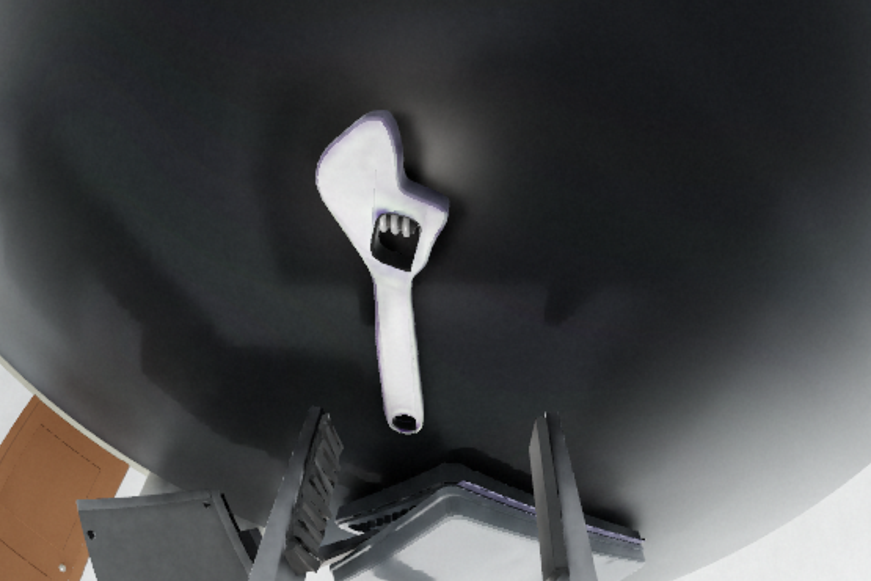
| finger-to-silver adjustable wrench gap | 8 cm |
| the spot at pixel column 61, row 335 lateral offset from the fingertips | 27 cm left |
| the spot at pixel column 61, row 335 distance to camera | 17 cm |
